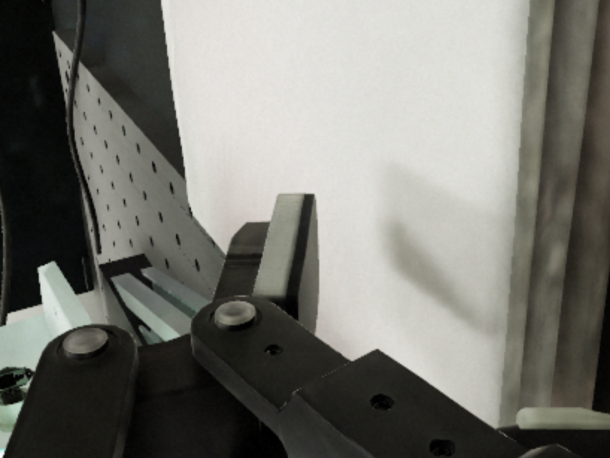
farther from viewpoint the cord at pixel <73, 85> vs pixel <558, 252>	the cord at pixel <73, 85>
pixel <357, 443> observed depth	8.6 cm
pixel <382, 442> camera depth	8.6 cm
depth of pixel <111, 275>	44.8 cm
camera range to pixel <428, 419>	8.8 cm
